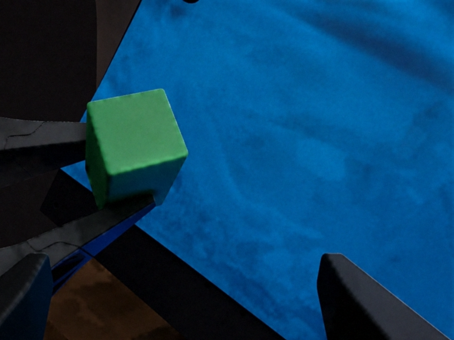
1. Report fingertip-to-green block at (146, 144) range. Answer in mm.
65 millimetres
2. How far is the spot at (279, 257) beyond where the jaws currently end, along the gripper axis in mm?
147 millimetres
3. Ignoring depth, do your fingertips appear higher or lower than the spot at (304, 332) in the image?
higher
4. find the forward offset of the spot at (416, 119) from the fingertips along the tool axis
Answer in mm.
160 millimetres
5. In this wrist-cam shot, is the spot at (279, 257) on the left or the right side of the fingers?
right
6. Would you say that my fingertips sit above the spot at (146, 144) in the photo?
no
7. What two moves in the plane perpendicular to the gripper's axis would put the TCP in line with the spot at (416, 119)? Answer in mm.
130 millimetres to the right, 30 millimetres down
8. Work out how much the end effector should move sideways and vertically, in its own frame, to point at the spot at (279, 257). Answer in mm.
60 millimetres to the right, 117 millimetres down
